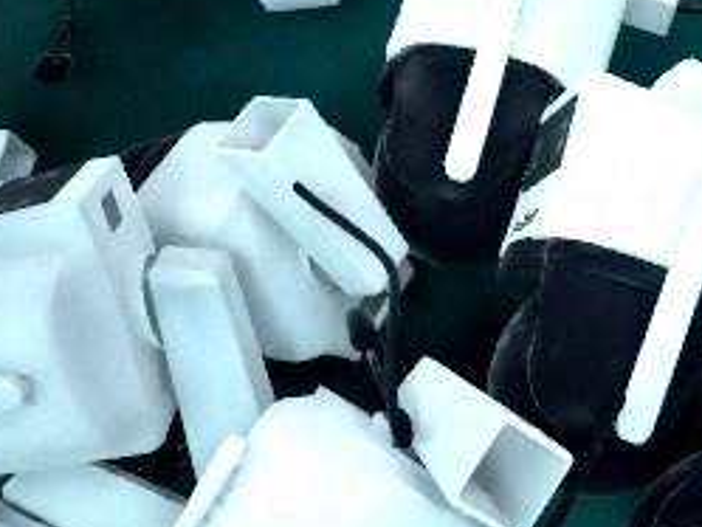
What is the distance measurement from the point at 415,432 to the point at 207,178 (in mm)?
170

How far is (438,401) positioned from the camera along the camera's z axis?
38.9 centimetres

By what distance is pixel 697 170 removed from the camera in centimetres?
38.9

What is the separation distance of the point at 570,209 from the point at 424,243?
106mm

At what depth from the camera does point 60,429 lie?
420 mm

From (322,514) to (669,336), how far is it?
0.469ft

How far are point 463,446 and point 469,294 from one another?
0.20 m

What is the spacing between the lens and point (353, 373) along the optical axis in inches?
21.57

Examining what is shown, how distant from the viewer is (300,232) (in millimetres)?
465

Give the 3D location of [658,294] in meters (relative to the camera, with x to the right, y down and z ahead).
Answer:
(0.120, 0.013, 0.381)

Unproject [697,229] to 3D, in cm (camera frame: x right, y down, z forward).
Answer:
(13.5, -1.3, 37.8)

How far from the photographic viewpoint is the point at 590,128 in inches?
16.15

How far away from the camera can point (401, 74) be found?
499mm

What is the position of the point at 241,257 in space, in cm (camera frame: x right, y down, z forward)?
(-4.7, -0.3, 47.2)

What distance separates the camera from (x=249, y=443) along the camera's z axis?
1.347 ft

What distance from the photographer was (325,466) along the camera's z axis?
1.216ft

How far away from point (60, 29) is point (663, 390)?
61.9 cm
